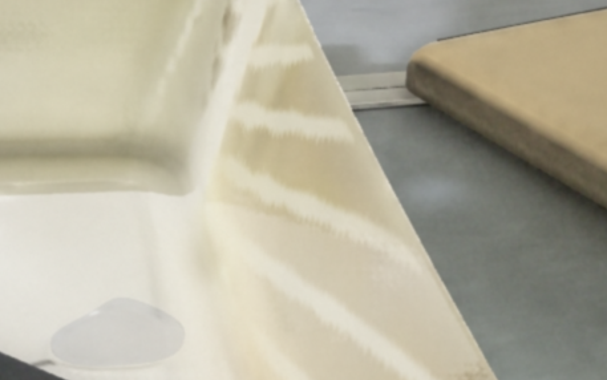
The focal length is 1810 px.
Prompt: how far is it the point at (383, 262) to the translucent plastic pick near (112, 332)
a: 6 cm
b: 3 cm
c: 11 cm
d: 2 cm
Response: a

Prompt: From this vantage point, how far off is the translucent plastic pick near (112, 332)?
a: 24 cm
b: 220 cm
c: 50 cm
d: 105 cm
Response: a

Prompt: Is the point at (501, 265) more distant from the camera than 10 cm?
a: No
b: Yes
Response: b

Prompt: Can you measure the point at (501, 265) to the point at (193, 286)?
a: 5 cm
b: 3 cm
Response: a

Prompt: From the camera's point of view, which is nearer: the point at (427, 48) or the point at (193, 286)?
a: the point at (193, 286)
b: the point at (427, 48)
Response: a

Prompt: How much extra distance from the camera does the point at (446, 148) have compared with the point at (383, 262)?
a: 13 cm
b: 6 cm
Response: a

